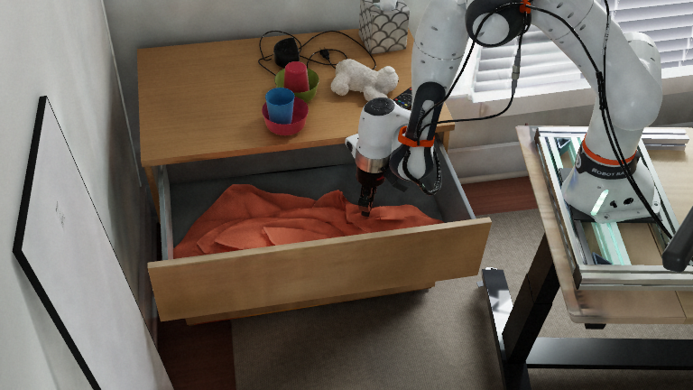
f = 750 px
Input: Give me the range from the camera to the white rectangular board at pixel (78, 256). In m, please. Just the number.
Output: 1.26
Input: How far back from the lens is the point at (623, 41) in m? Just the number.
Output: 1.45
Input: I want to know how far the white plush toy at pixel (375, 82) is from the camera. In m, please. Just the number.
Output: 1.99
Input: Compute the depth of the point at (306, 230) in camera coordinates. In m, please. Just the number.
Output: 1.94
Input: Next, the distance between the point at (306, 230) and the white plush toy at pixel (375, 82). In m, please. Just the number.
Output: 0.43
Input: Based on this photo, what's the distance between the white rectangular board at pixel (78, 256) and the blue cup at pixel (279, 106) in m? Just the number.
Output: 0.74
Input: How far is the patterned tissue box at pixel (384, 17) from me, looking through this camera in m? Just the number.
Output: 2.09
